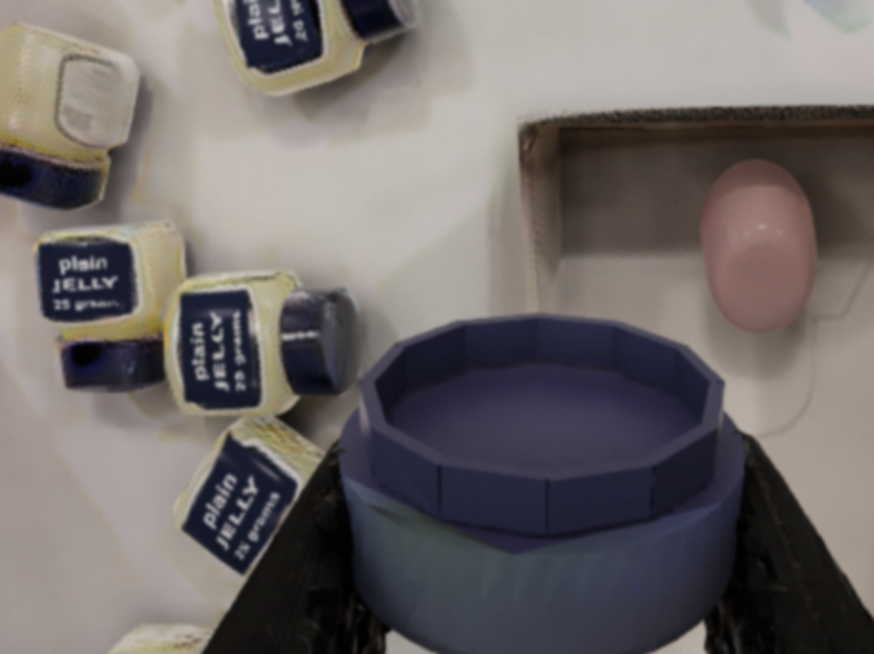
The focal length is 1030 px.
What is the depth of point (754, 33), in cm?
29.0
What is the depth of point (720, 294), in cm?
26.2
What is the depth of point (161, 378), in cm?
30.6
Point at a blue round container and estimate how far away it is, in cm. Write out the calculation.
Position in the image: (506, 429)
Edges: (345, 492), (741, 492)
Span in the image = 741 - 345 = 396 px
Physical span ~ 3.4 cm
Depth = focal length * physical span / span in the image = 1030 * 3.4 / 396 = 8.8 cm
